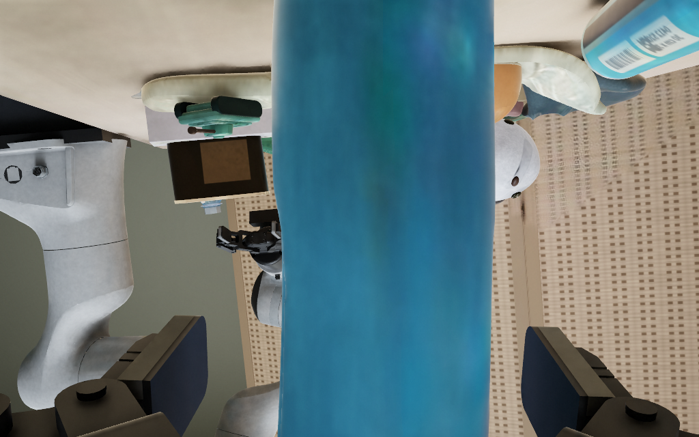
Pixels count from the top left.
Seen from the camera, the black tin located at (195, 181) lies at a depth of 582 millimeters.
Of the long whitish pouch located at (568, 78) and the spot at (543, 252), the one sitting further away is the spot at (543, 252).
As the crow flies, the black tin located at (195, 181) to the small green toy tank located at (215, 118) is 198 millimeters.
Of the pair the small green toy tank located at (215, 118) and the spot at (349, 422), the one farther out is the small green toy tank located at (215, 118).
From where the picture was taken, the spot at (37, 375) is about 795 millimeters away.
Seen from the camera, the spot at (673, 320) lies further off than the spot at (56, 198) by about 668 millimeters.
